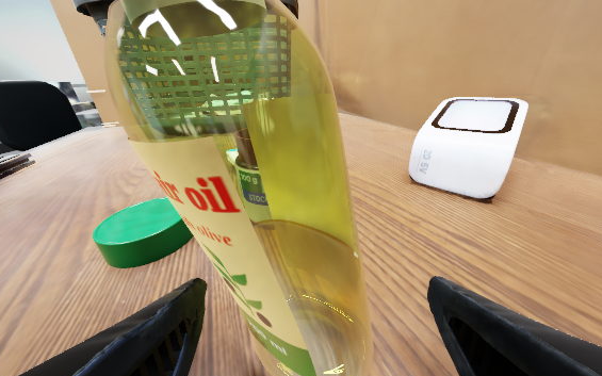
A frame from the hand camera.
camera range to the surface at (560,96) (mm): 247
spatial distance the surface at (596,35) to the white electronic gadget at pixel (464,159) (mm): 220
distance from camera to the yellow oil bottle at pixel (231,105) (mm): 34
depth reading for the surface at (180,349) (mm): 79
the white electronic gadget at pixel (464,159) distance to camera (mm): 204
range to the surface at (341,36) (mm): 650
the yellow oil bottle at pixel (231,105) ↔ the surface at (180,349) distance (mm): 86
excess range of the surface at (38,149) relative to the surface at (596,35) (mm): 318
